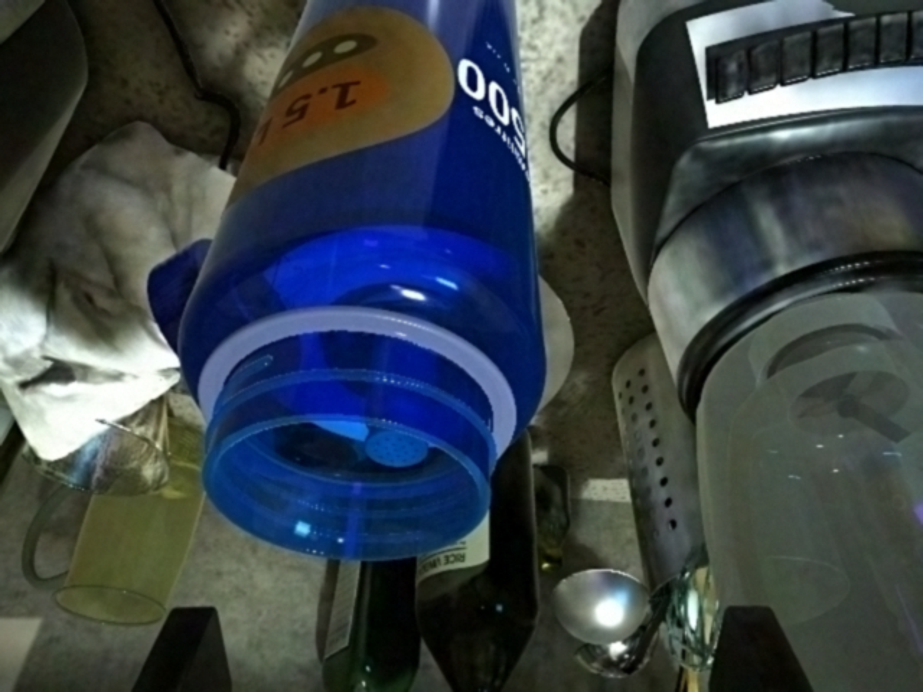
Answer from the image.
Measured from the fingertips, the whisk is 28.7 cm away.
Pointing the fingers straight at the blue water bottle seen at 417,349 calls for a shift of 1.1 cm to the left and 3.1 cm up.
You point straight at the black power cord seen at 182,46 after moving 14.0 cm to the left and 7.8 cm up.
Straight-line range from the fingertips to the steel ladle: 31.3 cm.
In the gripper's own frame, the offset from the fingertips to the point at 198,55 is 14.1 cm to the left, 7.2 cm up and 30.1 cm forward.
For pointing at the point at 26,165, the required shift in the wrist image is up.
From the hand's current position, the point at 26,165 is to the left.
